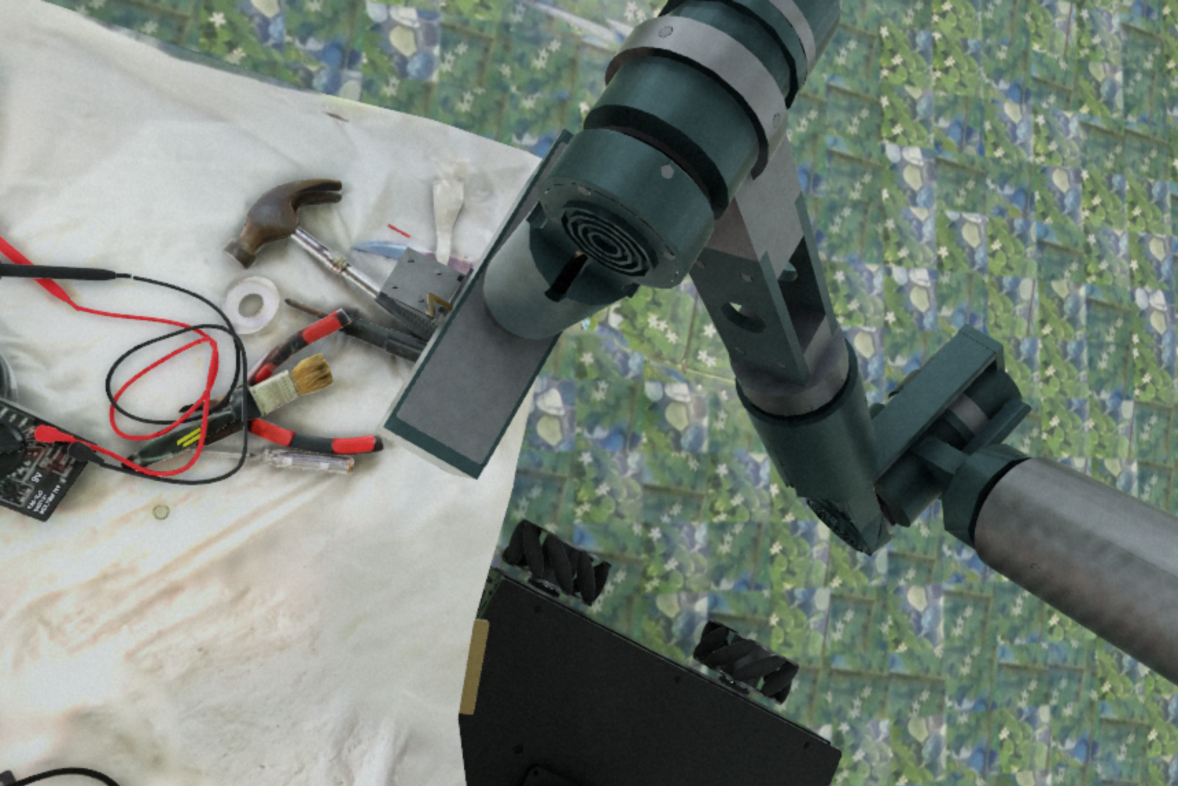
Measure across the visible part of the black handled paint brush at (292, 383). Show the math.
Actual size: about 7.1 cm
Edge pixels: (247, 403), (329, 367)
Apparent size = sqrt((329 - 247)^2 + (403 - 367)^2) = 90 px
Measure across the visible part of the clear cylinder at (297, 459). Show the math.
Actual size: about 8.4 cm
Edge pixels: (247, 454), (352, 465)
Apparent size = sqrt((352 - 247)^2 + (465 - 454)^2) = 106 px
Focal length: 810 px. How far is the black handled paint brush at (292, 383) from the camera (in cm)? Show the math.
Depth = focal length * actual size / apparent size = 810 * 7.1 / 90 = 63.9 cm
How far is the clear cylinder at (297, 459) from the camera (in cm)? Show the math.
Depth = focal length * actual size / apparent size = 810 * 8.4 / 106 = 64.2 cm
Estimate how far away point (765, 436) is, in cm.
36.8
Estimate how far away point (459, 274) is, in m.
0.405
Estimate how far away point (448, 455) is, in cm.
32.8
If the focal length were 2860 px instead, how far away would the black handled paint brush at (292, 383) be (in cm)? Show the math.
Depth = focal length * actual size / apparent size = 2860 * 7.1 / 90 = 225.6 cm
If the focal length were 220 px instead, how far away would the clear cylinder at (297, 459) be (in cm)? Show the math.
Depth = focal length * actual size / apparent size = 220 * 8.4 / 106 = 17.4 cm
